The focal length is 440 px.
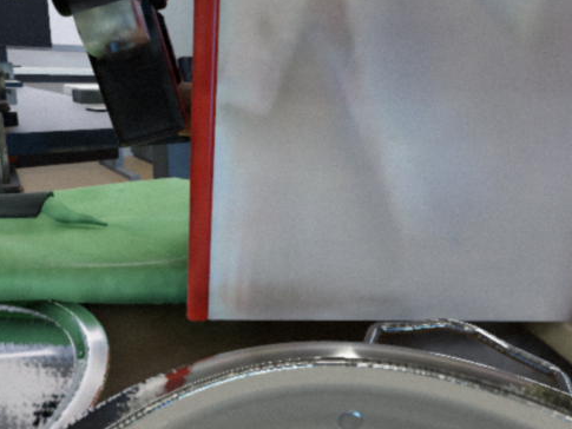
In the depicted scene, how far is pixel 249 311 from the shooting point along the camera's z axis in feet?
0.36

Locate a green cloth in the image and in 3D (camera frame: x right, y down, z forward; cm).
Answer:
[65, 248], at (-8.6, 1.3, 16.4)

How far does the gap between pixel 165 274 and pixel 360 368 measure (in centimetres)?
8.3

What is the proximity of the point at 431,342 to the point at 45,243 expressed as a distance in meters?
0.14

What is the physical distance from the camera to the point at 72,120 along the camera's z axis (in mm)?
404

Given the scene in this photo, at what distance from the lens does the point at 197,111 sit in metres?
0.09

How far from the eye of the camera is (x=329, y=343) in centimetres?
7.8

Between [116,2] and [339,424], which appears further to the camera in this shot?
[116,2]

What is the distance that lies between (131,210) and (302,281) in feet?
0.48

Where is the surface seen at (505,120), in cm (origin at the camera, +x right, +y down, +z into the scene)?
(4.9, -2.2, 10.5)

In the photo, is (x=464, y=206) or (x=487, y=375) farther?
(x=464, y=206)

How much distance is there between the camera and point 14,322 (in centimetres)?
12.3

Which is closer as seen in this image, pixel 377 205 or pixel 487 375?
pixel 487 375

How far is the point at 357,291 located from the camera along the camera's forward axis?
0.11 metres

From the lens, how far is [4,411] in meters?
0.09

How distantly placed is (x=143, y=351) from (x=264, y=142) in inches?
2.71

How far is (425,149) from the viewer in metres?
0.10

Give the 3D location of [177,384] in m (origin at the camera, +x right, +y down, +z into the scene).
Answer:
(-0.016, 0.025, 0.064)
